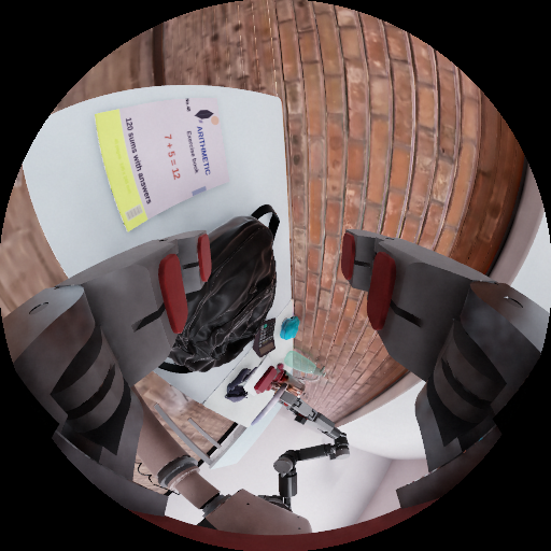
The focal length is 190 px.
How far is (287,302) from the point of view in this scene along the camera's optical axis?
0.874 m

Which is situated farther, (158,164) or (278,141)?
(278,141)

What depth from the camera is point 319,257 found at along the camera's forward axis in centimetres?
67.8

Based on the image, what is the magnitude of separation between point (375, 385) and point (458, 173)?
1.202 metres

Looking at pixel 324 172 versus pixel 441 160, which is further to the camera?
pixel 324 172

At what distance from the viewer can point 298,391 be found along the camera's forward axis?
0.984m

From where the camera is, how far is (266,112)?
37.0 centimetres

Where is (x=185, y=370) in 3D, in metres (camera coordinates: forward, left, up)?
(0.399, 0.224, -0.237)

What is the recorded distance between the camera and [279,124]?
427 mm

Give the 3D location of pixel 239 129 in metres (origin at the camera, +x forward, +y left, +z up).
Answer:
(0.334, 0.080, 0.326)

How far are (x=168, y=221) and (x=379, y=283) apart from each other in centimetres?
33.6

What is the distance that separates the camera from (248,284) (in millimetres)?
335

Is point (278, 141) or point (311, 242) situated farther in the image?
point (311, 242)

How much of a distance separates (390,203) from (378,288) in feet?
1.610

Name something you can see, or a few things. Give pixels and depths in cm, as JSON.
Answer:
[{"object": "dark blue cloth", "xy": [234, 396], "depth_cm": 62.7}, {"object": "dark calculator", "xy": [267, 330], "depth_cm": 73.9}, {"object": "clear green spray bottle", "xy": [308, 366], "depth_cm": 105.7}]

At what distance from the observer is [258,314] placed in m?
0.492

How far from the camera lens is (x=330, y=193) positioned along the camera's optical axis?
51.2 cm

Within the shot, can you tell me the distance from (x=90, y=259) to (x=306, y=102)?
60.6 centimetres
